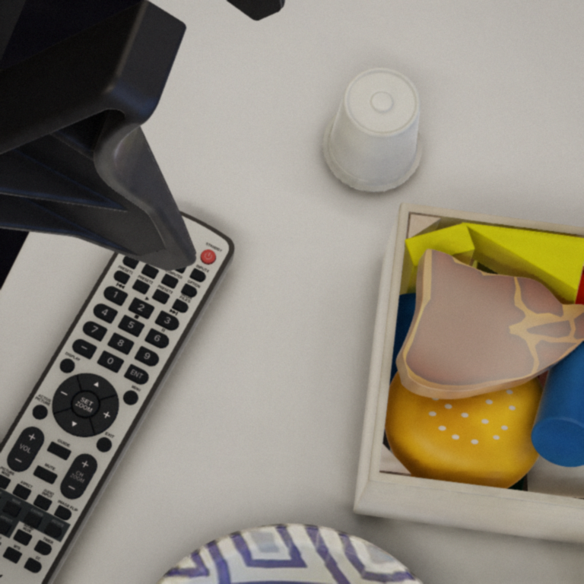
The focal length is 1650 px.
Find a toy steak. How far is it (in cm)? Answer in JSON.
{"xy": [508, 338], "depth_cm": 72.2}
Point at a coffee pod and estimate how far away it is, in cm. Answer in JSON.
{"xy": [388, 139], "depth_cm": 77.9}
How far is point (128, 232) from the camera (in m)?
0.39
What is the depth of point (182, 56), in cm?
83.9
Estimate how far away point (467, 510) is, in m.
0.73
